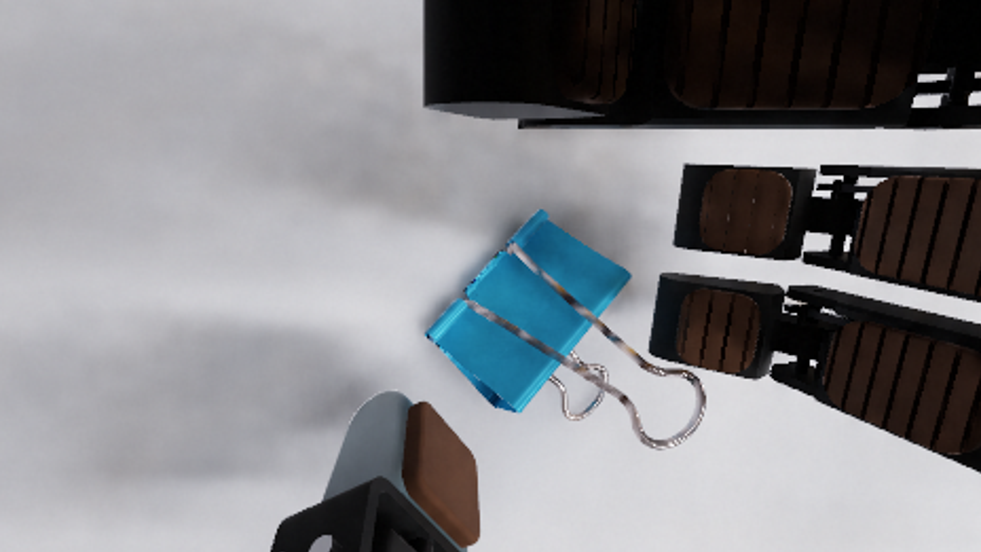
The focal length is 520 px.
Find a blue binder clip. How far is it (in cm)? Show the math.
Position in the image: (525, 341)
Edges: (483, 268), (676, 446)
Span in pixels = √((676 − 483)² + (446 − 268)²) = 263 px
Physical span ≈ 5.4 cm
Distance from the camera = focal length × physical span ÷ span in pixels = 520 × 5.4 ÷ 263 = 10.7 cm
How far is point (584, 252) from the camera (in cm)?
12.3
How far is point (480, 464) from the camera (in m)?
0.13
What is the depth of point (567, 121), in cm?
6.4
